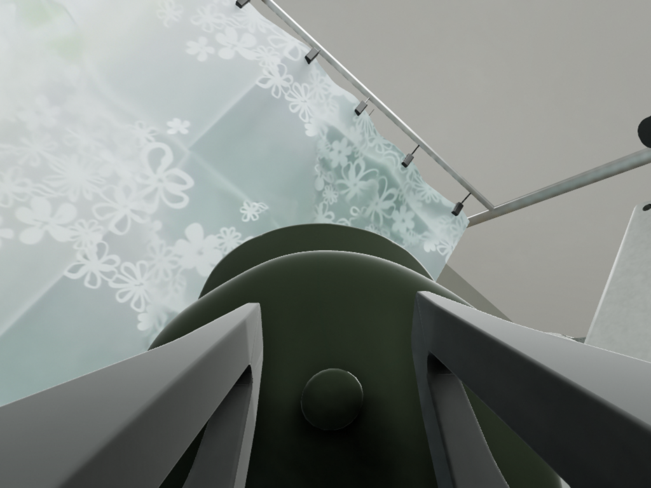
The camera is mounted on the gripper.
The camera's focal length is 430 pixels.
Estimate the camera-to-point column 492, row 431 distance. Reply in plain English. Its depth is about 4.4 inches.
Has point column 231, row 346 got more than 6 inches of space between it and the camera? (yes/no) no
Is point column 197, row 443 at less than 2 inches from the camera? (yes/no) no
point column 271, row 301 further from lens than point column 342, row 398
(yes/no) yes
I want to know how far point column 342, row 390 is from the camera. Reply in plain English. Approximately 4.0 inches.
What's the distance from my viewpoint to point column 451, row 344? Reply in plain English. Roughly 2.7 inches from the viewpoint.
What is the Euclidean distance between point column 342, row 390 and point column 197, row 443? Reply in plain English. Estimated: 1.7 inches.
